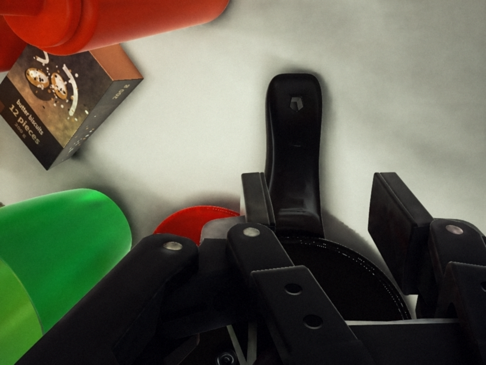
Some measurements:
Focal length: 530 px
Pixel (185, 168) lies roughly 4.3 inches from the fingertips.
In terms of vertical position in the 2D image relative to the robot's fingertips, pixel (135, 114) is further up.
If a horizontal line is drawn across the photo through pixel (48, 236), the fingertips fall above it.
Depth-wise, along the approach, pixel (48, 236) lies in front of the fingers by 2.3 inches.
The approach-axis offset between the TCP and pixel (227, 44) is 3.3 inches.
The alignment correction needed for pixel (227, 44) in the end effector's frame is 1.1 inches to the left and 1.3 inches up.
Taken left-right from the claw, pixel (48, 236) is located 4.4 inches to the left.
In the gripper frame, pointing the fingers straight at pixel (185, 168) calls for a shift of 2.0 inches to the left and 1.2 inches down.
